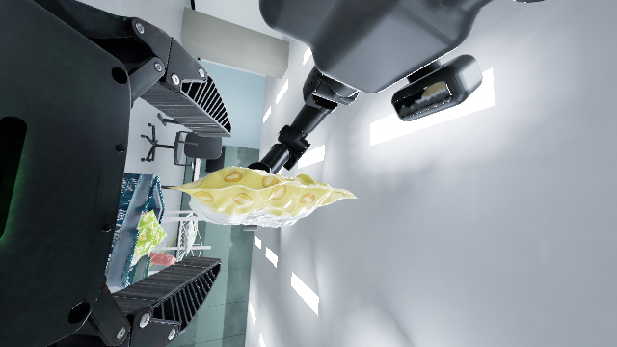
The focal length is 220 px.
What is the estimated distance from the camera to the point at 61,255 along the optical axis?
2.14 inches

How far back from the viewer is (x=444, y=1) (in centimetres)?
30.2

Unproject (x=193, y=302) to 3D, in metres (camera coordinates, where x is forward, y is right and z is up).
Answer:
(0.129, -0.068, -0.076)

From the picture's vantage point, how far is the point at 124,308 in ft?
0.31

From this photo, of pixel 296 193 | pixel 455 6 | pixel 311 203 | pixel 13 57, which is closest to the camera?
pixel 13 57

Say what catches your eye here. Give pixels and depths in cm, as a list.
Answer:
- yellow silver snack bag (247, 199): 22.1 cm

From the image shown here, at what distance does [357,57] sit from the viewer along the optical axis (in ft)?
1.34

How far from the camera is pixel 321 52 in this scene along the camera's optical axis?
16.90 inches

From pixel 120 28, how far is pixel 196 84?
1.79 inches

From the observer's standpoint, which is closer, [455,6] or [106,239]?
[106,239]

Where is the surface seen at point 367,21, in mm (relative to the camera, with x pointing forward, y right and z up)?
(333, 91, 232)

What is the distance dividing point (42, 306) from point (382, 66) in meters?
0.48

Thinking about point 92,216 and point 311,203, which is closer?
point 92,216

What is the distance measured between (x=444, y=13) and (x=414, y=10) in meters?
0.05

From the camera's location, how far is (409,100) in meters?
0.46

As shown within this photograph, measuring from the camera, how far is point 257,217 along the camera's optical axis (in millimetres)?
282

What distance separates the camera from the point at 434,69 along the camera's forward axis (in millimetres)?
432

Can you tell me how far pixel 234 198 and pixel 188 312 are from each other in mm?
108
